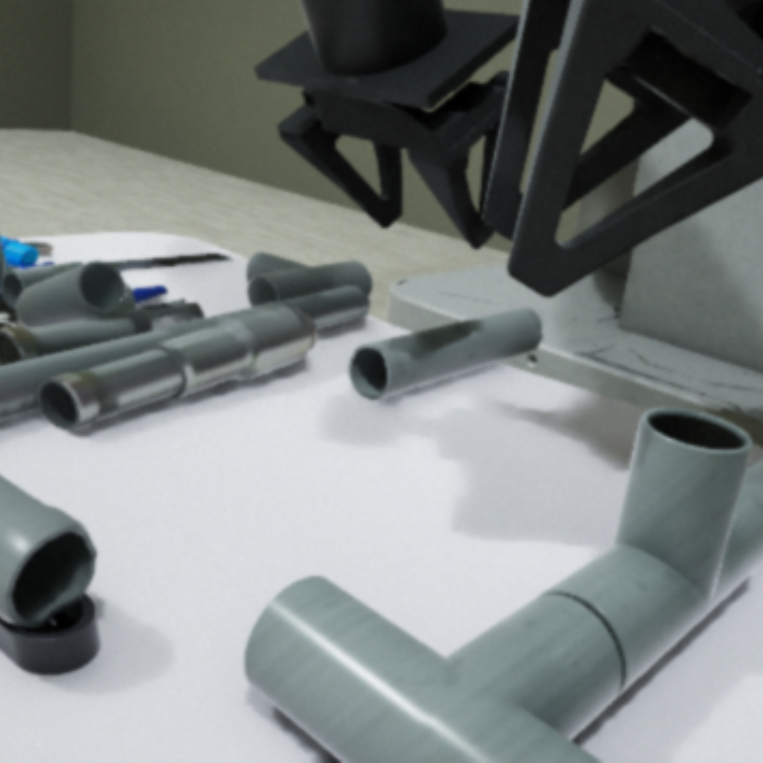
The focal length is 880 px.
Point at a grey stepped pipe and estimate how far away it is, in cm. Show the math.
Position in the image: (291, 332)
Endpoints: (38, 406), (313, 323)
Size in the image = sqrt((313 - 38)**2 + (406 - 323)**2) = 287 px
Physical size ~ 13.9 cm
Distance from the camera = focal length * physical size / size in the image = 880 * 13.9 / 287 = 42.6 cm
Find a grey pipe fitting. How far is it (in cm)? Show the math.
Position in the image: (671, 577)
Endpoints: (580, 601), (752, 443)
Size in the image = sqrt((752 - 580)**2 + (601 - 443)**2) = 234 px
Physical size ~ 6.6 cm
Distance from the camera = focal length * physical size / size in the image = 880 * 6.6 / 234 = 24.8 cm
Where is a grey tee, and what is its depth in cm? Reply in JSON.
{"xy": [514, 684], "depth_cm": 19.5}
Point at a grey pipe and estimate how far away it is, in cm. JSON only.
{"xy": [398, 355], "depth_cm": 42.6}
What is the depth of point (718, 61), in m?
0.200
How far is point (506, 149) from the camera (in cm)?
28.5
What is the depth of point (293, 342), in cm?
43.6
